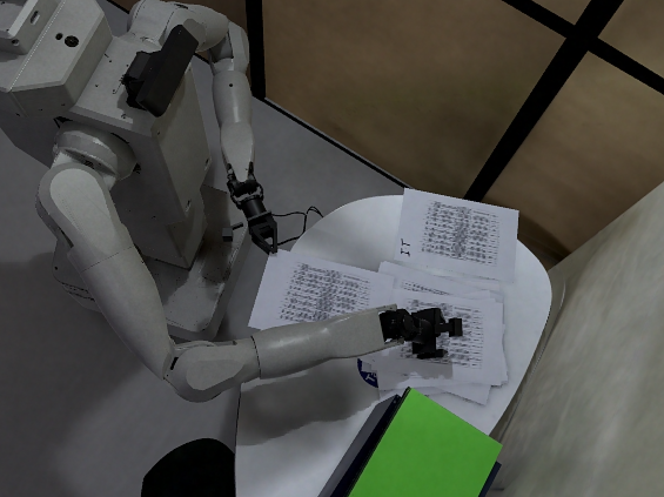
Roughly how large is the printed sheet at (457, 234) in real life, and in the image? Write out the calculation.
Actual size ≈ 32.6 cm
Edges: (399, 223), (515, 246)
Size in the image = sqrt((515 - 399)^2 + (246 - 223)^2) = 118 px
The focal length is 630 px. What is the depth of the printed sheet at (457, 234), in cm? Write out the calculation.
Depth = focal length * actual size / size in the image = 630 * 32.6 / 118 = 174.1 cm
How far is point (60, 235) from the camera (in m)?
1.231
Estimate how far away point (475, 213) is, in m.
1.744
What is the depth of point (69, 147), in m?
1.194
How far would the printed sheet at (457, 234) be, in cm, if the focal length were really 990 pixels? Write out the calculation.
Depth = focal length * actual size / size in the image = 990 * 32.6 / 118 = 273.5 cm
